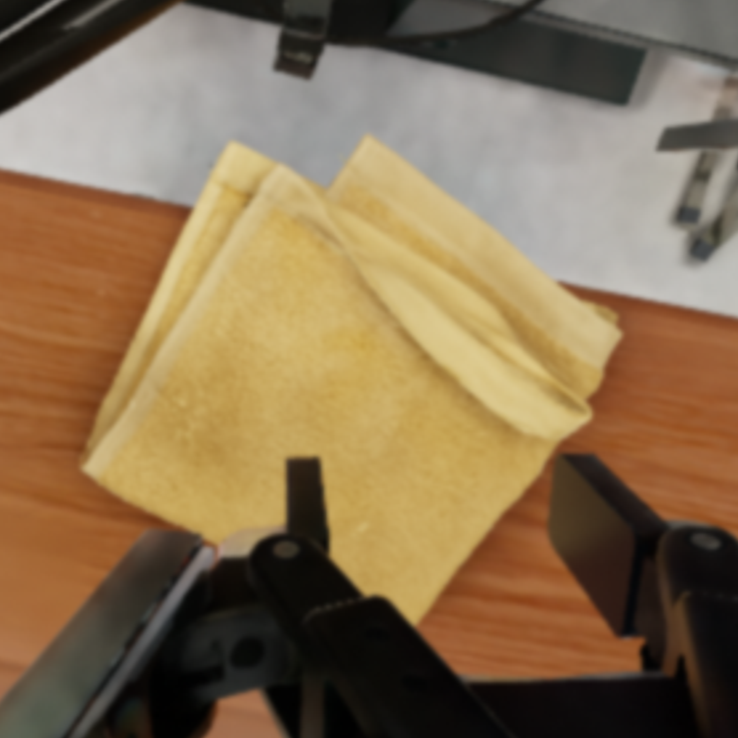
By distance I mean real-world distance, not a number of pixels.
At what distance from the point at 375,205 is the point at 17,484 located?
20.9 cm

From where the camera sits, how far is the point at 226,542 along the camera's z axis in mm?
127

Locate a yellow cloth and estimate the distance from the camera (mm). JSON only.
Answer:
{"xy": [418, 394], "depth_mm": 325}

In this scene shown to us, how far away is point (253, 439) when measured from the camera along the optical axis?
0.318 metres

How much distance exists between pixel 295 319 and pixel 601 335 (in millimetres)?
124

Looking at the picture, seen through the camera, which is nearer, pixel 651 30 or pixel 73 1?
pixel 73 1

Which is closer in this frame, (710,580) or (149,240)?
(710,580)

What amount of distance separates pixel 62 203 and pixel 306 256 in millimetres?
107

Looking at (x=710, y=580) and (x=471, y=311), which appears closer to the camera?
(x=710, y=580)

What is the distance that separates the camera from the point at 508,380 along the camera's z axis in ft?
1.026

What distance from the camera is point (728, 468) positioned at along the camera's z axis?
0.373m

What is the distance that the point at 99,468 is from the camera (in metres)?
0.306

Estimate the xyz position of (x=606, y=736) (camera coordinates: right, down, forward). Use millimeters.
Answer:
(26, 41, 85)

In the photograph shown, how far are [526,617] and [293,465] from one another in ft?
0.887

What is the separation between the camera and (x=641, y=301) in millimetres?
354

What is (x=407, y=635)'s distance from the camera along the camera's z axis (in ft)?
0.295

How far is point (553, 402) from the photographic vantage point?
31.2cm

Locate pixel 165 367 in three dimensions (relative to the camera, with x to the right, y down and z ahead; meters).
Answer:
(-0.088, 0.000, 0.313)
